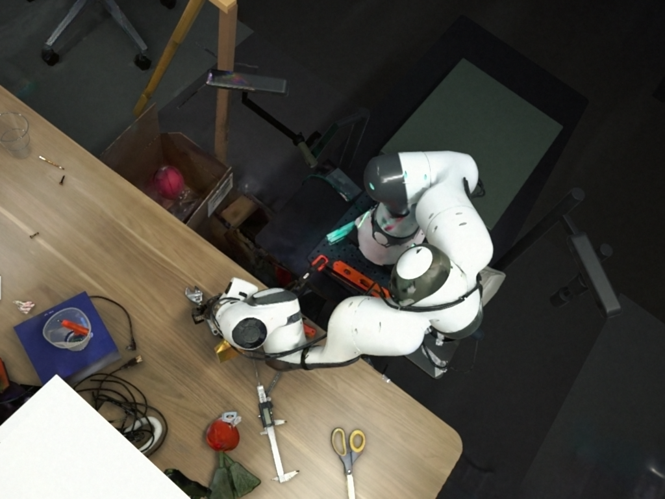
Distance from camera to the yellow handled scissors at pixel x=349, y=461: does it exceed 2 m?
No

Distance from camera to the digital caliper at pixel x=263, y=410: does it exceed 0.76 m?
Yes

Distance from camera to the orange spirit level at pixel x=363, y=286: does it exceed 0.65 m?
Yes

Distance from camera to the surface at x=236, y=306: does it exceed 2 m?
No

